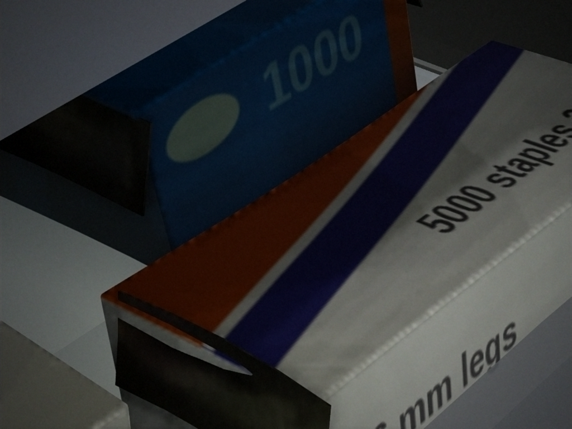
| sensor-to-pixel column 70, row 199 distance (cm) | 30.2 |
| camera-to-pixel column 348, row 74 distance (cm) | 30.2 |
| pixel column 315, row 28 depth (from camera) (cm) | 29.0 |
